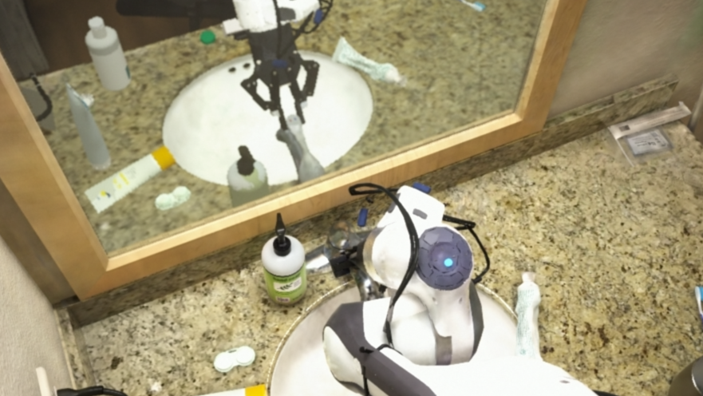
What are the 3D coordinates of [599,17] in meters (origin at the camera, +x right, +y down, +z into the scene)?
(0.394, -0.287, 1.190)

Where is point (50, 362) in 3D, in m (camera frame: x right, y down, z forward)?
(-0.399, 0.217, 1.014)

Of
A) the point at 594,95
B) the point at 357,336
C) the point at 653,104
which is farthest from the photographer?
the point at 653,104

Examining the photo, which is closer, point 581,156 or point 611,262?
point 611,262

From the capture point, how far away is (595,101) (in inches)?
55.18

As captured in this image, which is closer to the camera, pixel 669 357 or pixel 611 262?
pixel 669 357

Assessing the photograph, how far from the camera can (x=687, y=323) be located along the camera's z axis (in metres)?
1.24

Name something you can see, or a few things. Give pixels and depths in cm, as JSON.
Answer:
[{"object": "silver metal cup", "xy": [702, 387], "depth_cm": 117.0}, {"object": "clear flat plastic packet", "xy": [645, 144], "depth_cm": 144.1}, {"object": "soap bottle", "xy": [291, 283], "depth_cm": 119.1}, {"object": "crumpled white toothpaste tube", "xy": [524, 348], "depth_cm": 118.7}]

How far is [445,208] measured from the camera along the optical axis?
1.36m

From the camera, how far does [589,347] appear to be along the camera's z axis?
3.992 feet

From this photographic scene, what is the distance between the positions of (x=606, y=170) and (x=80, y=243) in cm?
93.3

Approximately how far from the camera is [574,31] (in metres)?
1.16

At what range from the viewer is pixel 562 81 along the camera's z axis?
129.7cm

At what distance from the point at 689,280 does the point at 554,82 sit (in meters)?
0.41

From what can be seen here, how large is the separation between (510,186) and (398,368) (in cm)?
72.6

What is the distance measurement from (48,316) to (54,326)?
2.7 cm

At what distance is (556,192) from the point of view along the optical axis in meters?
1.38

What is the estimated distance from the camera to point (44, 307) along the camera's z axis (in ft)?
3.61
